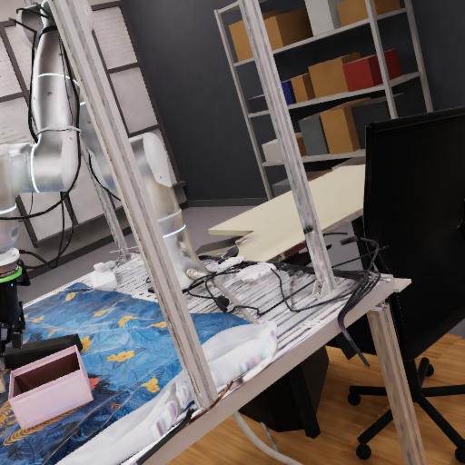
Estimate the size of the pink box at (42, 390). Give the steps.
True size ≈ 16.2 cm
Opposite edges: (10, 403), (87, 372)
Size in pixels = sqrt((87 - 10)^2 + (403 - 372)^2) = 83 px
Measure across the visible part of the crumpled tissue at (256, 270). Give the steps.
True size ≈ 9.8 cm
Opposite edges: (239, 278), (272, 264)
Size in pixels = sqrt((272 - 239)^2 + (278 - 264)^2) = 36 px
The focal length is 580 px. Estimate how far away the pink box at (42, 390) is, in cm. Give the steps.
Distance from the camera = focal length * true size / size in pixels = 580 * 16.2 / 83 = 113.2 cm
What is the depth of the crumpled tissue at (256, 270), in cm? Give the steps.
Distance from the camera = focal length * true size / size in pixels = 580 * 9.8 / 36 = 157.9 cm
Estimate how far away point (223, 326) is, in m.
1.321
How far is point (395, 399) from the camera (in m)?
1.409
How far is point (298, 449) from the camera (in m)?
2.019
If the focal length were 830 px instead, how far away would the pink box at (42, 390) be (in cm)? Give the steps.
Distance from the camera = focal length * true size / size in pixels = 830 * 16.2 / 83 = 162.0 cm
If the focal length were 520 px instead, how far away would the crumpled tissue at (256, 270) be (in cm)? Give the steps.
Distance from the camera = focal length * true size / size in pixels = 520 * 9.8 / 36 = 141.6 cm
